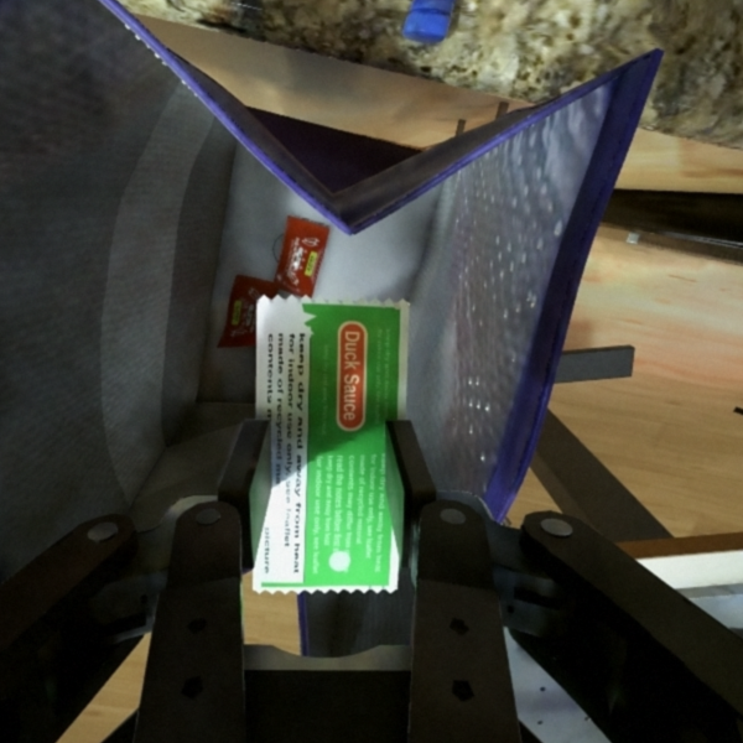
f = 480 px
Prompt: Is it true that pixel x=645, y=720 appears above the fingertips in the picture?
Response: No.

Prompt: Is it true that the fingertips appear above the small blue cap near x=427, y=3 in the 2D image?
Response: No.

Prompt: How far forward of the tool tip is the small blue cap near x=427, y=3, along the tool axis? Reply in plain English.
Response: About 16.1 centimeters along the axis.

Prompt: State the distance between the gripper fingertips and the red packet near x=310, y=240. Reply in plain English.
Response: About 37.2 centimeters.

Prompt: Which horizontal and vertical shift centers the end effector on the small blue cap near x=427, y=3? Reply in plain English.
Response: The offset is 5.1 centimeters to the right and 16.4 centimeters up.

